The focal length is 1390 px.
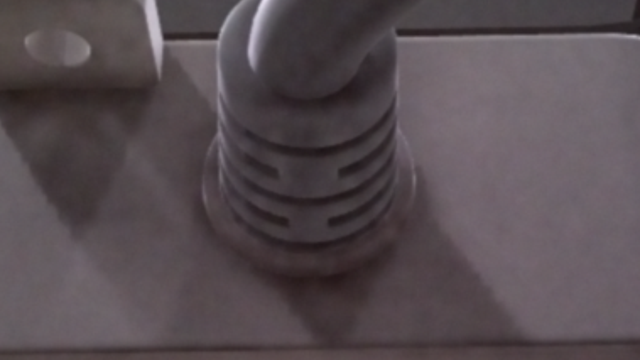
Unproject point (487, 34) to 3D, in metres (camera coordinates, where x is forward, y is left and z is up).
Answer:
(0.108, -0.013, 0.011)

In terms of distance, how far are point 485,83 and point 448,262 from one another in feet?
0.052

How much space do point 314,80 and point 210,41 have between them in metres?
0.030

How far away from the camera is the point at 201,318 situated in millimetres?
95

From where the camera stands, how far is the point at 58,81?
10.5 centimetres

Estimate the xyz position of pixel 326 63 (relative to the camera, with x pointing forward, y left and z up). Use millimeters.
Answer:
(77, 0, 6)

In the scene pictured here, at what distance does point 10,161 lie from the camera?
102mm

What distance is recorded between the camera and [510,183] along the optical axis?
100 millimetres

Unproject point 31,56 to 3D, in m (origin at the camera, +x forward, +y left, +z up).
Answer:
(0.103, 0.021, 0.009)

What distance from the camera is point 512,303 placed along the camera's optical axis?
3.73 inches

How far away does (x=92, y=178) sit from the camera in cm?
10.1

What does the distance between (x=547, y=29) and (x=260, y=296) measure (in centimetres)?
3.2

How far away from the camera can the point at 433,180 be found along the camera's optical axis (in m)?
0.100

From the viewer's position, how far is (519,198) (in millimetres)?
99

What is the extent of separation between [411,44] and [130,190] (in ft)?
0.080

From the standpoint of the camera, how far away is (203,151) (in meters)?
0.102

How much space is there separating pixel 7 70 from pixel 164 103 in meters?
0.012
